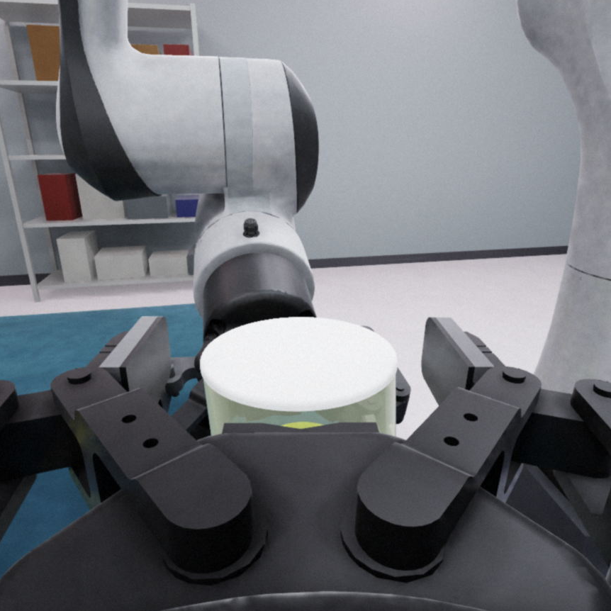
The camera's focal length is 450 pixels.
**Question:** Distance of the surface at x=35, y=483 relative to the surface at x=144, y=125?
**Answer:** 275 mm

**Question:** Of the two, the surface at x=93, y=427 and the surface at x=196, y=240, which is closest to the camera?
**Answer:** the surface at x=93, y=427

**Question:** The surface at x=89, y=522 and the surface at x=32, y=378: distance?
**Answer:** 509 mm

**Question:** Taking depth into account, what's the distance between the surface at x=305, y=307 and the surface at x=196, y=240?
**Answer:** 150 mm

